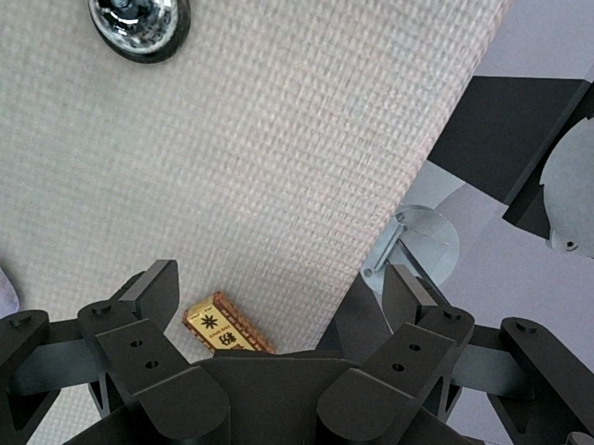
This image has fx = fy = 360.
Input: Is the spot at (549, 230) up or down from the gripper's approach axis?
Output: Down.
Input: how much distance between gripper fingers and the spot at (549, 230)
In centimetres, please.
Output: 37 cm.
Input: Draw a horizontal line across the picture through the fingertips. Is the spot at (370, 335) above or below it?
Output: Below.
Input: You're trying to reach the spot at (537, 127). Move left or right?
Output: Right.
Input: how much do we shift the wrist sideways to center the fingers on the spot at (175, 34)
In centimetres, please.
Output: 9 cm left.
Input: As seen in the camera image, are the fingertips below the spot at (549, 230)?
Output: Yes.
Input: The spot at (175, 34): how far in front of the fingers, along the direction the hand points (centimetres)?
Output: 19 cm.
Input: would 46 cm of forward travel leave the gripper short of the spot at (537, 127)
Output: No.
